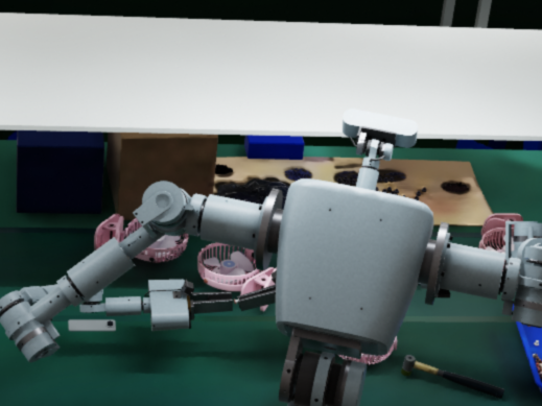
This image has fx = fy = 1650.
Input: Depth of the spot at (258, 237) from the viewer?
Output: 3.26 metres
Input: Depth reading at the small hammer at (407, 368)?
Output: 3.82 metres
Input: Would the spot at (512, 193) be more than 2 metres from the camera in this shot? (yes/no)
Output: yes
Input: What's the length of the vector from the spot at (288, 176) to the spot at (508, 154)?
Output: 0.68 metres
Input: Tell me the distance from the viewpoint to the spot at (501, 320).
Output: 4.07 metres
